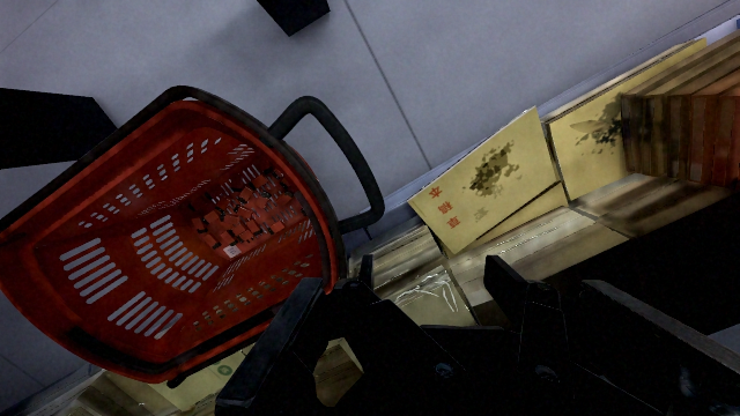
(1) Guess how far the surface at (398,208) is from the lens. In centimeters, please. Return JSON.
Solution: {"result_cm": 54.0}
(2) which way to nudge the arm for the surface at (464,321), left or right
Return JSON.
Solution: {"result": "right"}
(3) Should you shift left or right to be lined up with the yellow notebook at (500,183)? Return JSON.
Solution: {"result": "right"}
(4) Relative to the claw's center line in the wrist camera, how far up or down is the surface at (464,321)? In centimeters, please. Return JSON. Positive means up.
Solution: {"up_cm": -14.4}
